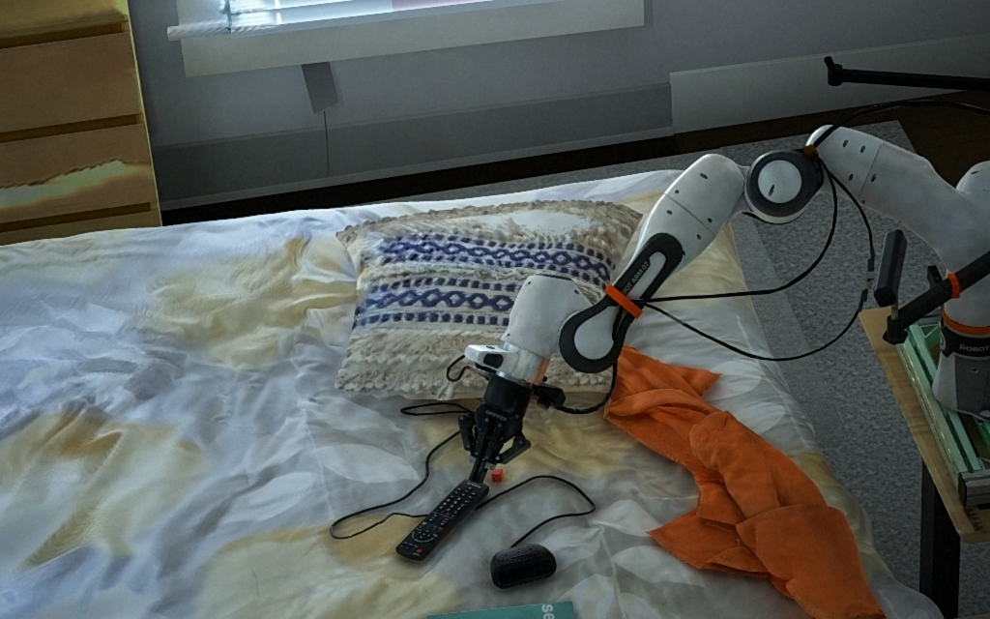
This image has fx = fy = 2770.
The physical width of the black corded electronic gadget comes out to 0.06 metres.
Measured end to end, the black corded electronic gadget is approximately 0.10 metres.
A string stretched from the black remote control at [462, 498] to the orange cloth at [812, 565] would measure 0.62 metres.
